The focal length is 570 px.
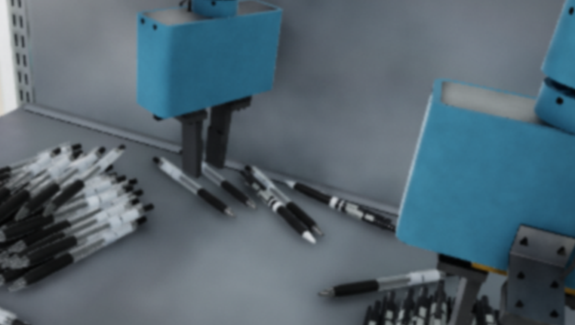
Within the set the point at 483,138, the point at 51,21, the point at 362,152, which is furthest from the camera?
the point at 51,21

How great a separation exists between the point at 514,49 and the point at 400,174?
17.3 centimetres

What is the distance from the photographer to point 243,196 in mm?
594

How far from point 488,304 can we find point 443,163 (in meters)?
0.227

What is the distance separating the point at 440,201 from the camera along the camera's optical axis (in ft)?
0.979

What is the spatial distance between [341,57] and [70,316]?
0.355 metres

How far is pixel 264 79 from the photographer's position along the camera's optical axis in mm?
565

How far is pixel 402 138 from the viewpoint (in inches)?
23.87

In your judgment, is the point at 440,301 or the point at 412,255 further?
the point at 412,255

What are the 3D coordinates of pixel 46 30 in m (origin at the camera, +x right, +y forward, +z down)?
(-0.299, 0.688, -0.164)

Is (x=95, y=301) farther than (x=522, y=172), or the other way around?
(x=95, y=301)

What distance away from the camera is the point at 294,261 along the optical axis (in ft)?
1.729

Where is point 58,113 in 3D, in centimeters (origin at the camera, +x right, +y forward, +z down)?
(-29.5, 71.7, -6.3)

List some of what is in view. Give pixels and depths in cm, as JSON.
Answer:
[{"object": "pen", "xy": [224, 209], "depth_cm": 57.1}]

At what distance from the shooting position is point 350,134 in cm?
62.2

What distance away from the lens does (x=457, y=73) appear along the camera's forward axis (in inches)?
22.03

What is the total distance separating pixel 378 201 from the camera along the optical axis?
642 mm

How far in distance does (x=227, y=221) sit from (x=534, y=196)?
0.340 metres
